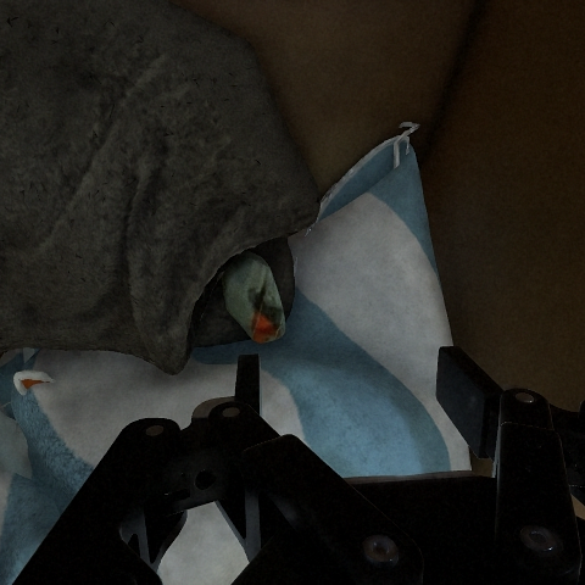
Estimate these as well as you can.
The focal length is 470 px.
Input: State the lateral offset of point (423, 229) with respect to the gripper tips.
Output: 3in right to line up with point (423, 229).
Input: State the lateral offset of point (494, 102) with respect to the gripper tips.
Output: 5in right to line up with point (494, 102).
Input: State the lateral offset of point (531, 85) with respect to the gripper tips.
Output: 5in right to line up with point (531, 85).
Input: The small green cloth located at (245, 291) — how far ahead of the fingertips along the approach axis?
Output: 5in from the fingertips.
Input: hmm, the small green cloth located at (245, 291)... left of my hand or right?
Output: Left!
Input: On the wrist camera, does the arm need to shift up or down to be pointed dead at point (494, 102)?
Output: Up from the camera's view.
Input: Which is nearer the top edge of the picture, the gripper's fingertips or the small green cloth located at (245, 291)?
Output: The small green cloth located at (245, 291) is nearer the top of the picture than the gripper's fingertips.
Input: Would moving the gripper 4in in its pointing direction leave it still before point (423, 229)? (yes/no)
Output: Yes
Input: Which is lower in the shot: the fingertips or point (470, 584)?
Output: In the shot, point (470, 584) appears lower than the fingertips.
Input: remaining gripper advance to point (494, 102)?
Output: Point (494, 102) is 6in ahead.
